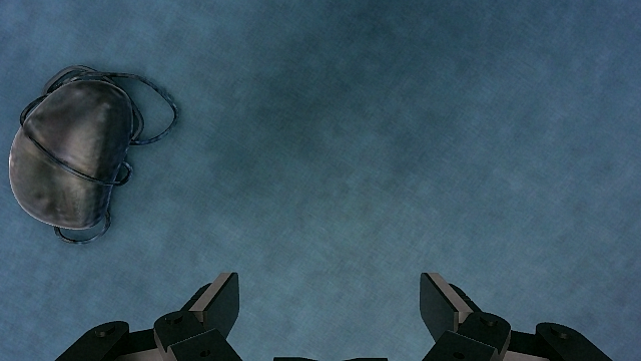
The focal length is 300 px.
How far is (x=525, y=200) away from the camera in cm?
22.5

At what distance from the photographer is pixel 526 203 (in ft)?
0.739

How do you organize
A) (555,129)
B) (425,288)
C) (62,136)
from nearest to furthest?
(425,288), (62,136), (555,129)

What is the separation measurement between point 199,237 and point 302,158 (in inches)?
4.05

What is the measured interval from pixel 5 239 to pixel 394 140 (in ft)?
1.053

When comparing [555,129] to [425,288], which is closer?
[425,288]

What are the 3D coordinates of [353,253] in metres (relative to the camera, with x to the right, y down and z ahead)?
(0.025, 0.057, 0.235)

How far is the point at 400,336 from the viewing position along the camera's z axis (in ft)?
0.793

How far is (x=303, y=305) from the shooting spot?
0.242 m

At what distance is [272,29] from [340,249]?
0.171 metres

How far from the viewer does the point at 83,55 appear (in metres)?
0.226

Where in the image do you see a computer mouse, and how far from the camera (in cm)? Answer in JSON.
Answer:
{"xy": [86, 142], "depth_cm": 20.0}

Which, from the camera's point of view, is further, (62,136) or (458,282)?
(458,282)

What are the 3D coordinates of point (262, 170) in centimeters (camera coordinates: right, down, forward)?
(-4.4, -0.7, 23.0)

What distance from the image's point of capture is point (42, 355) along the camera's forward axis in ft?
0.841

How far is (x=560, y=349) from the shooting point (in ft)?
0.269

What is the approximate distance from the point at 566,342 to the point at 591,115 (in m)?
0.203

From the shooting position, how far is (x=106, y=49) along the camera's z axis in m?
0.224
